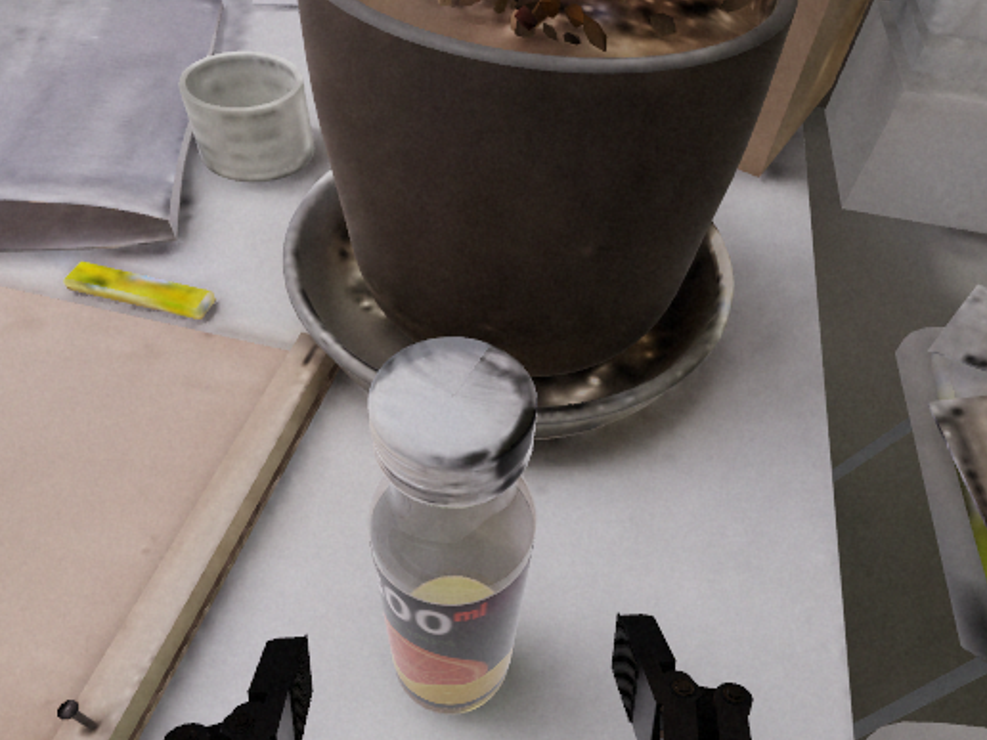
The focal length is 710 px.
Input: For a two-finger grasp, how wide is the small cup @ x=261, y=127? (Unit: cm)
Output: 8.3
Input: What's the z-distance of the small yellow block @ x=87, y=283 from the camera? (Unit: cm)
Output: 43.4
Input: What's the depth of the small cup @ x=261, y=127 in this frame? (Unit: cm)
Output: 49.1
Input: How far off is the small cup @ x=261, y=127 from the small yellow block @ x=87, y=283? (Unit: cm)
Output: 15.9
